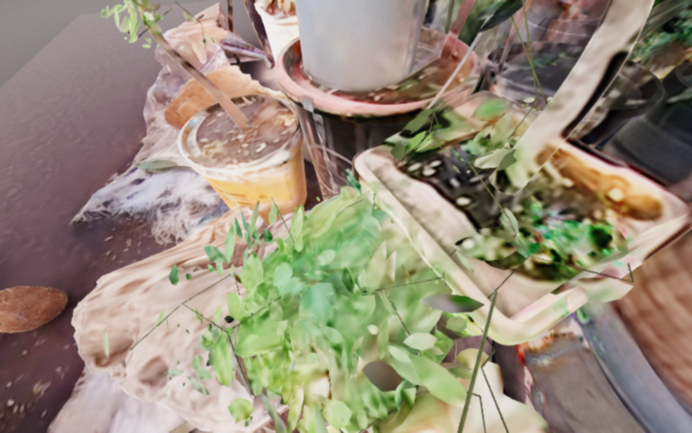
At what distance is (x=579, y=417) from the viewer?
0.232m

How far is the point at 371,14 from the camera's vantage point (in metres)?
0.219

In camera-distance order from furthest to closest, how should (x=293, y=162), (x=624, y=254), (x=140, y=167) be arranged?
(x=140, y=167), (x=293, y=162), (x=624, y=254)

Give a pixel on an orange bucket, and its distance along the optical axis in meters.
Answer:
(252,157), 0.333 meters

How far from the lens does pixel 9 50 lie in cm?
120.2

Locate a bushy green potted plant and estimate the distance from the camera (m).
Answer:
(378, 300), 0.129 m

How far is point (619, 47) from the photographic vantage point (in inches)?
4.59

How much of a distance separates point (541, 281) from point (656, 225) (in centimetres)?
12.2

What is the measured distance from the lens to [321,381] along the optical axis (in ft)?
0.462

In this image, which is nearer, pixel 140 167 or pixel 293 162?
pixel 293 162

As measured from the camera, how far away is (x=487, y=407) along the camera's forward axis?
0.350ft

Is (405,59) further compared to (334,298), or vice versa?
(405,59)

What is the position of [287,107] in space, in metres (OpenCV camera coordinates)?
(-0.101, -0.188, 0.404)

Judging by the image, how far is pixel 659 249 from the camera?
149 mm

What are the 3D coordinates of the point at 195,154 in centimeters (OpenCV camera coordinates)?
(-22.0, -9.0, 34.0)

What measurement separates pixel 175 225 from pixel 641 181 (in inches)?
27.17

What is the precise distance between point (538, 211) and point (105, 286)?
395 millimetres

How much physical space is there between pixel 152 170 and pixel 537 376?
0.865m

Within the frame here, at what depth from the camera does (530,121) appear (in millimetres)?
242
